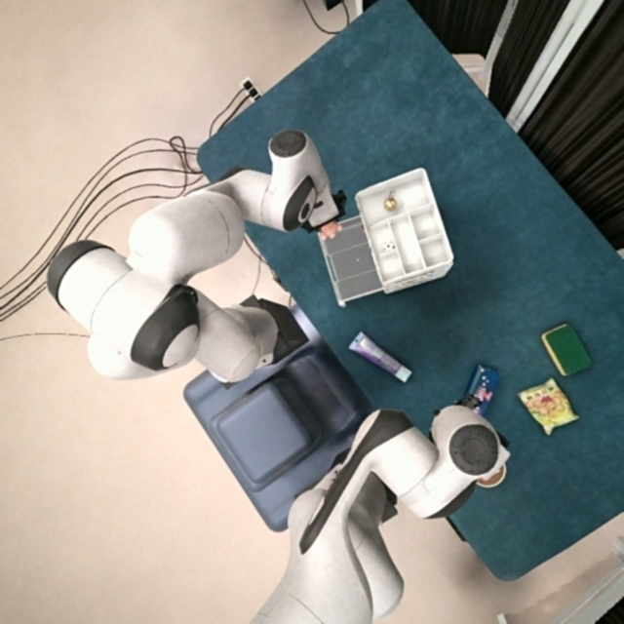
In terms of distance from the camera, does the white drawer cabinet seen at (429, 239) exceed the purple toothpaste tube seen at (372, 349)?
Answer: no
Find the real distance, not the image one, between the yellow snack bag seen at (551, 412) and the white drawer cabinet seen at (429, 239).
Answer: roughly 52.5 cm
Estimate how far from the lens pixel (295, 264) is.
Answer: 131.9 cm or so.
